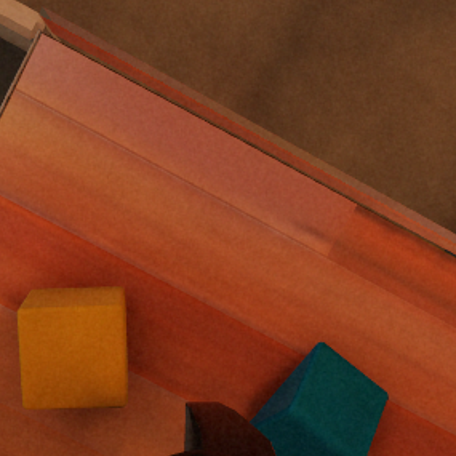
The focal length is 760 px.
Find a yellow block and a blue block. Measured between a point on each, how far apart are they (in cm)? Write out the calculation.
Yellow block: pixel (80, 370), depth ≈ 20.9 cm
Blue block: pixel (301, 420), depth ≈ 22.3 cm
Gap in the image plane ≈ 6.6 cm
Depth gap = 22.3 - 20.9 = 1.4 cm
Straight-line distance = √(gap in the image plane² + depth gap²) = √(6.6² + 1.4²) = 6.7 cm
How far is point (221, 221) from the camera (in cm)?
23.1
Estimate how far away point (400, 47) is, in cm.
73.9
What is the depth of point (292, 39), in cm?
73.8
